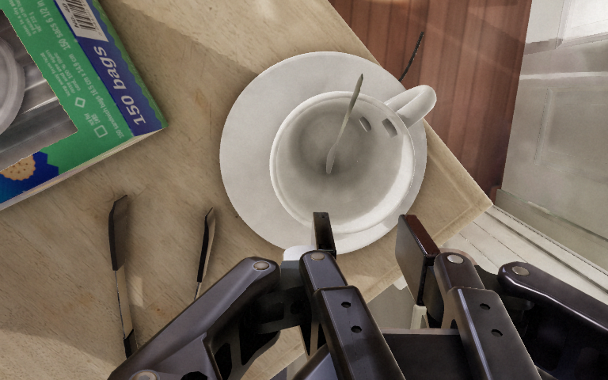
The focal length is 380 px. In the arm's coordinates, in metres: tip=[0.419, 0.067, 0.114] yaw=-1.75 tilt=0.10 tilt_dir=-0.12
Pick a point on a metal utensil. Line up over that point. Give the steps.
Metal utensil: pixel (359, 82)
Going straight down, the gripper lands at: (330, 158)
Gap right in the picture: about 0.003 m
Gap up in the picture: about 0.064 m
Picture right, in the arm's axes = (cos(yaw), sin(yaw)) = (cos(-1.75), sin(-1.75)) = (-0.178, -0.984)
Picture up, in the arm's axes = (-sin(yaw), cos(yaw)) = (0.984, -0.178)
Move = gap right * picture right + gap up * picture up = 0.003 * (-0.178, -0.984) + 0.064 * (0.984, -0.178) = (0.062, -0.014) m
Target = tip + move = (0.419, 0.067) + (0.062, -0.014) = (0.481, 0.053) m
Distance to move = sqrt(0.062^2 + (-0.014)^2) = 0.064 m
Lined up before moving (within 0.02 m)? 0.064 >= 0.02, so no
